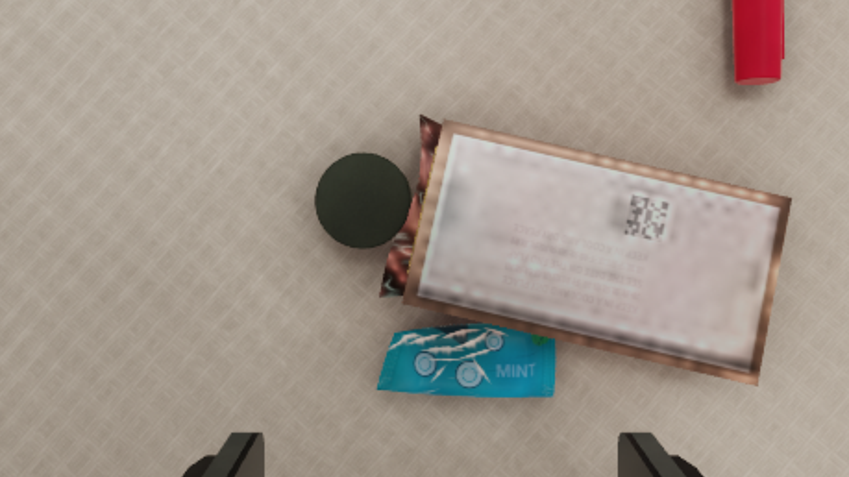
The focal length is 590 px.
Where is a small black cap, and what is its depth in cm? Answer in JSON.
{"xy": [378, 200], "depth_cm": 18.7}
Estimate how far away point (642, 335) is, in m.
0.18
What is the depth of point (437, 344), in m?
0.20
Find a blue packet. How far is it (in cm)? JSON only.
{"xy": [418, 366], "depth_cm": 19.8}
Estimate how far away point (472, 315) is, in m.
0.18
